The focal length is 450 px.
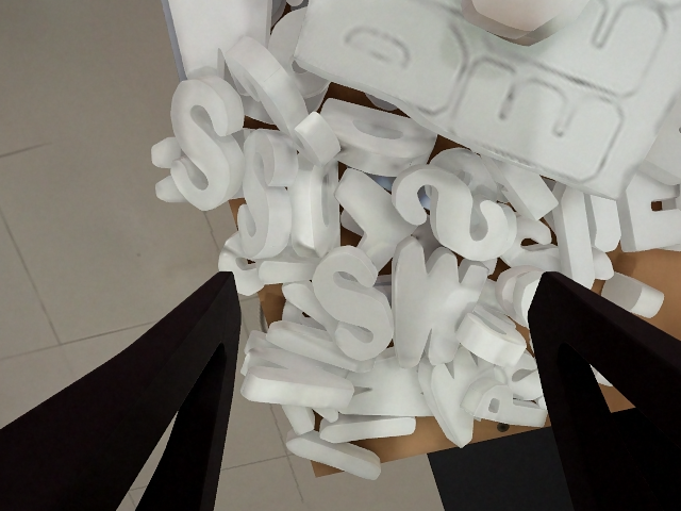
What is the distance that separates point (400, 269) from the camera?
0.768 feet

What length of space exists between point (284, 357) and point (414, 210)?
0.11 meters

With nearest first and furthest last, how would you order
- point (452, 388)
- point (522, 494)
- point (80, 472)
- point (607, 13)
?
point (80, 472) < point (607, 13) < point (452, 388) < point (522, 494)

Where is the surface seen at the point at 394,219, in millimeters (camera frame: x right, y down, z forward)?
(29, -19, 241)

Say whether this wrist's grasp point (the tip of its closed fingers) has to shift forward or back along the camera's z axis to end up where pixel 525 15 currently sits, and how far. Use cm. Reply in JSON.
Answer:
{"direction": "forward", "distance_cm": 4.8}

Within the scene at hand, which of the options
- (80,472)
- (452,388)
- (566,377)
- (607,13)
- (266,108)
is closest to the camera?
(80,472)

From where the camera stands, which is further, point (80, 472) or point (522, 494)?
point (522, 494)

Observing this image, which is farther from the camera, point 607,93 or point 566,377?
point 607,93

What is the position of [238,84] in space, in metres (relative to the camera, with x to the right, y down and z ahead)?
(-0.050, -0.084, 0.224)

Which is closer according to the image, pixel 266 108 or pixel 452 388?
pixel 266 108

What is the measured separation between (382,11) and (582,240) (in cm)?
16.0

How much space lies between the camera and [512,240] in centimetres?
24.4

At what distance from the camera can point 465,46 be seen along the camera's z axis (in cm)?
17.2

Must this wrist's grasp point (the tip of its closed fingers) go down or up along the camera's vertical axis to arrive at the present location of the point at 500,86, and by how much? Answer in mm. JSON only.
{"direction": "up", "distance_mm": 73}

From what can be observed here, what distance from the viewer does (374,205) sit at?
239 millimetres

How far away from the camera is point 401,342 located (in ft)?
0.81

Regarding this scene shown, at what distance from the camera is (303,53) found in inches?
6.81

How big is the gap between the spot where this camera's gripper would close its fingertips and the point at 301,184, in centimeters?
13.8

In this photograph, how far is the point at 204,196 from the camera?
0.23m

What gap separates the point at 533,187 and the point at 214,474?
7.69 inches

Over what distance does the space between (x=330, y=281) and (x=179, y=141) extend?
0.337 feet

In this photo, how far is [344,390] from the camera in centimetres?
24.8

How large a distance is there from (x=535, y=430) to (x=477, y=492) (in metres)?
0.15

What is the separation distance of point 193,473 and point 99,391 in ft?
0.11

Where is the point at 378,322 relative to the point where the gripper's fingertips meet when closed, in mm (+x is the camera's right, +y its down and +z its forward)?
(10, 27, 139)

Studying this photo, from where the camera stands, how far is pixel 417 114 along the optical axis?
181 mm

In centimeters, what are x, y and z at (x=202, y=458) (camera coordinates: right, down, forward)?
(-2.4, 3.6, 8.0)
